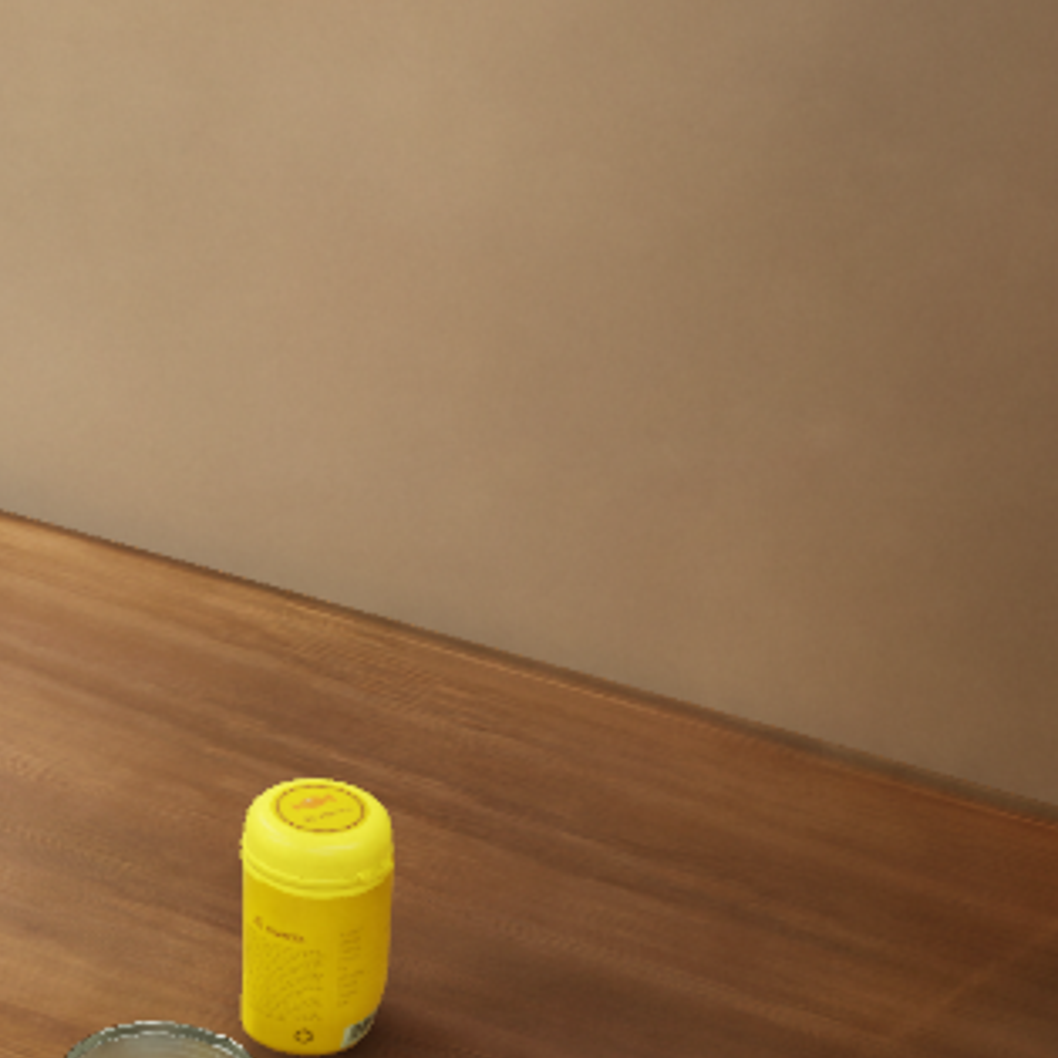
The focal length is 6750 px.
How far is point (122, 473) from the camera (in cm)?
285.6
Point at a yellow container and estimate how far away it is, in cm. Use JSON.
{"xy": [321, 894], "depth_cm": 250.5}
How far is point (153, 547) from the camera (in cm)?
286.9
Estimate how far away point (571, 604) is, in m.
2.796
